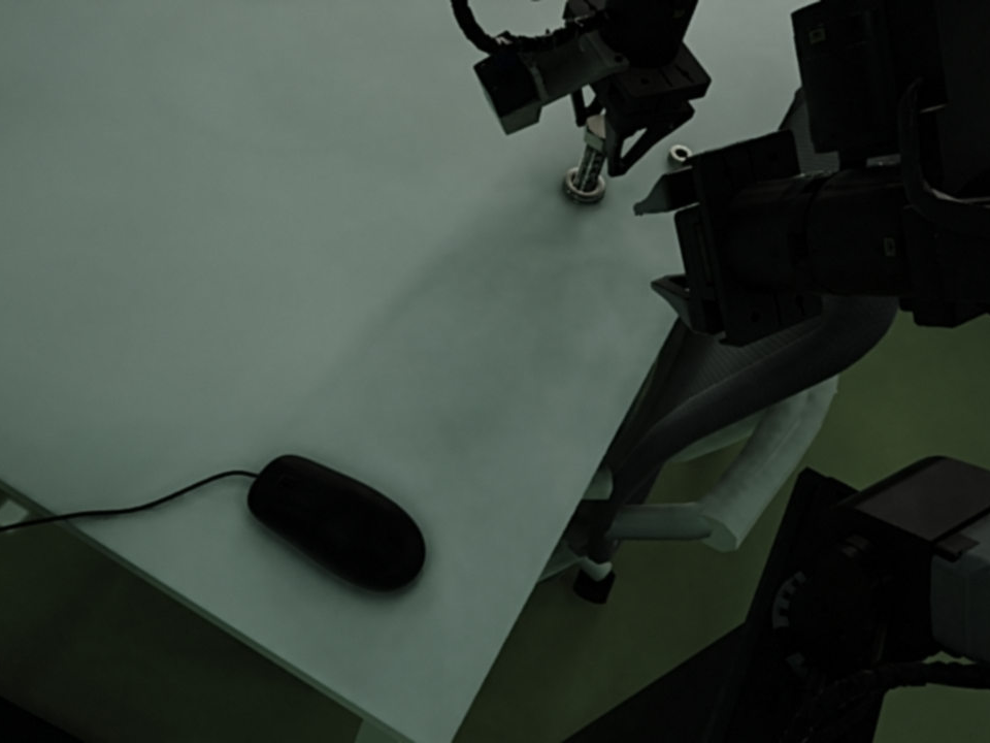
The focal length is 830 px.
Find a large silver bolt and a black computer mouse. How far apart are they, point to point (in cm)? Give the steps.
Large silver bolt: pixel (587, 175), depth ≈ 66.0 cm
Black computer mouse: pixel (333, 512), depth ≈ 46.9 cm
Offset in the image plane ≈ 28.7 cm
Depth offset = 66.0 - 46.9 = 19.1 cm
Distance = √(offset in the image plane² + depth offset²) = √(28.7² + 19.1²) = 34.5 cm
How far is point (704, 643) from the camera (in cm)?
125.6
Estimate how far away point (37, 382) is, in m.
0.522
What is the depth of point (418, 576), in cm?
49.4
